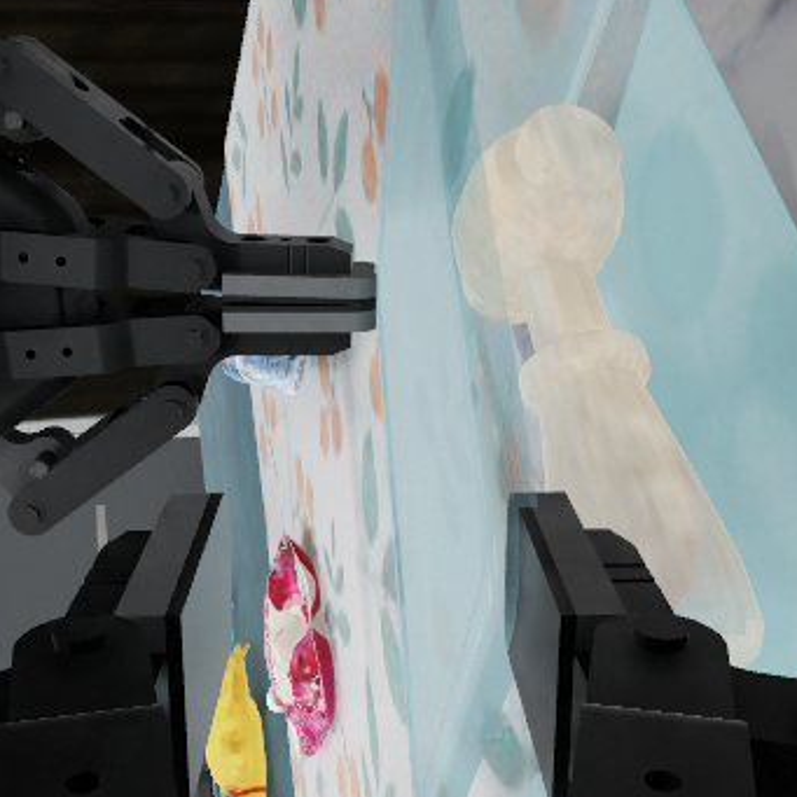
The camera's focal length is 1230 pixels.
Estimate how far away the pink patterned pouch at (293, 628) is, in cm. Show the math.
Physical span ~ 10.6 cm
Edges: (278, 542), (316, 752)
Apparent span = sqrt((316 - 278)**2 + (752 - 542)**2) = 213 px
Distance from the camera = focal length * physical span / apparent span = 1230 * 10.6 / 213 = 61.2 cm
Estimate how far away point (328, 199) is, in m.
0.51
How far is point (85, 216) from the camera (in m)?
0.31
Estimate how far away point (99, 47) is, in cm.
131.7
